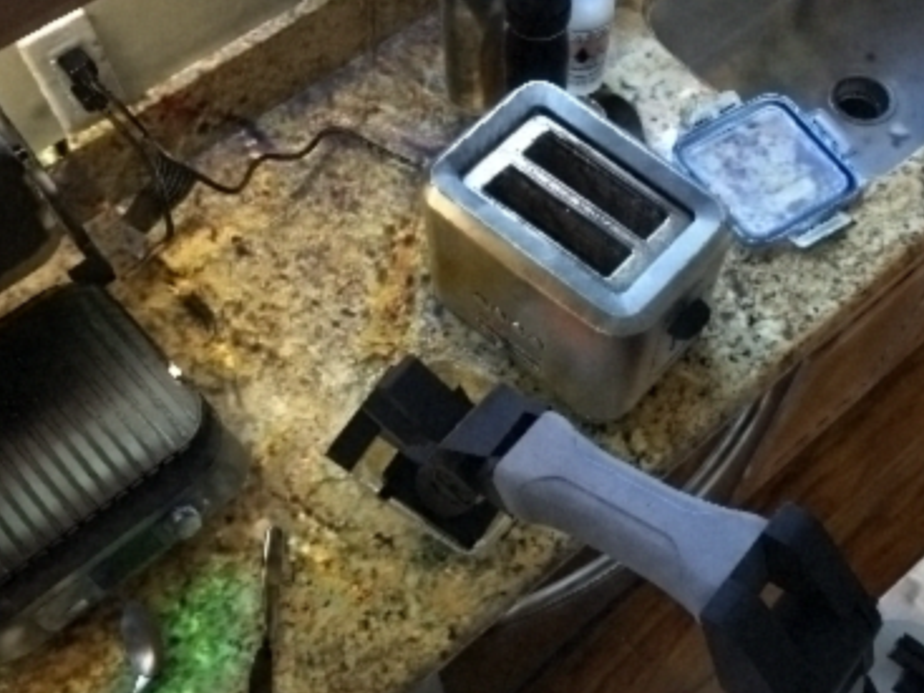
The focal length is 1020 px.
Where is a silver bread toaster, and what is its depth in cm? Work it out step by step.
Pixel: (537, 255)
Edge pixels: (446, 146), (694, 341)
Apparent span = sqrt((694 - 446)**2 + (341 - 146)**2) = 315 px
Actual span ~ 28.8 cm
Depth = focal length * actual span / apparent span = 1020 * 28.8 / 315 = 93.3 cm
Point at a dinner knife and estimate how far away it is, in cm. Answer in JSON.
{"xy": [263, 679], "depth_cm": 92.6}
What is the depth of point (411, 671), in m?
0.937
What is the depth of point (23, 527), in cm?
89.0
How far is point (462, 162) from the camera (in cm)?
93.3
